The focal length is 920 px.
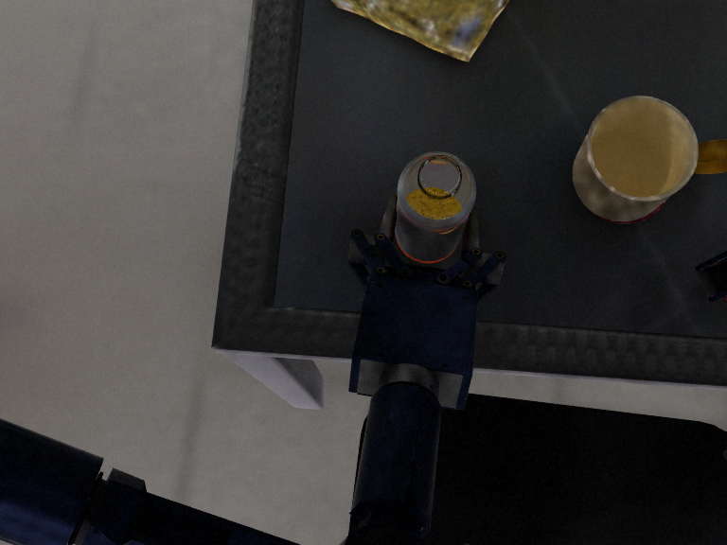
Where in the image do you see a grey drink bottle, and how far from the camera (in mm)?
(426, 217), 682 mm

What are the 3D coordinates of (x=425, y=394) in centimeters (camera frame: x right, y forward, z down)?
(4.0, 59.7, 7.9)

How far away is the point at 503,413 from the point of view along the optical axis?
1.157 m

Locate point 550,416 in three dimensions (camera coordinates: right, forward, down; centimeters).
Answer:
(23.4, 115.5, 18.1)

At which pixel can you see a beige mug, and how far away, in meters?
(648, 153), 0.841 meters

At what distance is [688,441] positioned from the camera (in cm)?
114.4

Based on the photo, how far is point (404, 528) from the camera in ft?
1.781

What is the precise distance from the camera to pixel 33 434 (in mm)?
509

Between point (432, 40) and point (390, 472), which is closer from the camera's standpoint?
point (390, 472)

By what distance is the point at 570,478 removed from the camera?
3.734 ft

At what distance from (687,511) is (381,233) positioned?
25.48 inches

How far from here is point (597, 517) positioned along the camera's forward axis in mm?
1127

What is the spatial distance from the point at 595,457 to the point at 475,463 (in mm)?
149

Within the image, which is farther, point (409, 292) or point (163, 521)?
point (409, 292)

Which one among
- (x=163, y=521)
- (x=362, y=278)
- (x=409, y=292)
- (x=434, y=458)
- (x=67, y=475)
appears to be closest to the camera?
(x=67, y=475)

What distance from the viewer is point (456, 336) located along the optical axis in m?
0.637

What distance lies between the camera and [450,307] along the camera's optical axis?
656 millimetres

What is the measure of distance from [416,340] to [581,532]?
60.7 cm

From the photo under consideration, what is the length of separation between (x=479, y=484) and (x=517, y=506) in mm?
53
